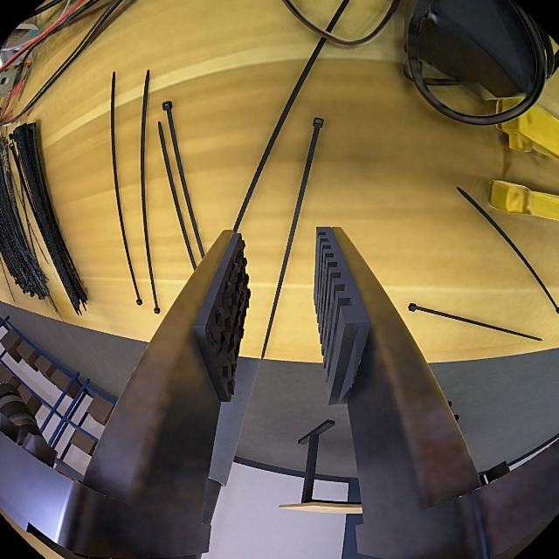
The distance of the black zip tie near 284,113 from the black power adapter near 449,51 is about 9.2 centimetres.
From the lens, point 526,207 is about 8.9 centimetres away.
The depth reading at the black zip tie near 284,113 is 11.1 centimetres.
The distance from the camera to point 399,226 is 13.8 centimetres.
